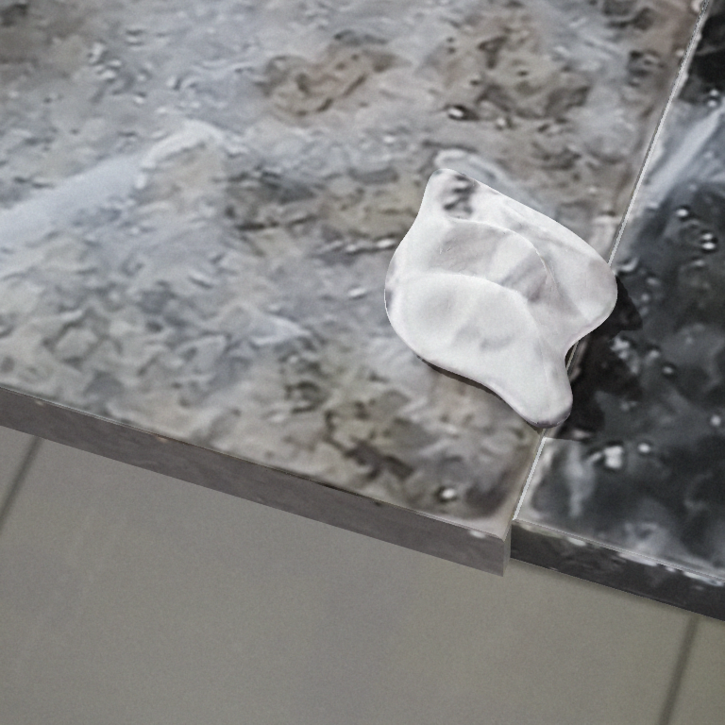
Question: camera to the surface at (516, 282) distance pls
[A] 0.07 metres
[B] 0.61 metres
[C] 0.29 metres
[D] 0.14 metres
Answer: B

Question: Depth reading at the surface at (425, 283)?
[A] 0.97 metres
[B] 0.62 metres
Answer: B

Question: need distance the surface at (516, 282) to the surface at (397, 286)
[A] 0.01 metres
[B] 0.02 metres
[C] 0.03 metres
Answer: C

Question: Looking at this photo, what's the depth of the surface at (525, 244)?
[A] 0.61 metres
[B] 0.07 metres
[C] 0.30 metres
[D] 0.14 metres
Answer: A

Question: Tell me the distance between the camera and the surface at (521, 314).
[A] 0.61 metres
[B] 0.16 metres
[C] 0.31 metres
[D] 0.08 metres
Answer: A

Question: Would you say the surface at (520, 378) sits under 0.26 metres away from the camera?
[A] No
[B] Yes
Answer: A

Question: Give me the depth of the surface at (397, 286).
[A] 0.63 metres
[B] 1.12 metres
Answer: A

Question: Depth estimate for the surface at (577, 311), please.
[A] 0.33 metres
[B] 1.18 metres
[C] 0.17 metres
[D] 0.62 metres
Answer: D

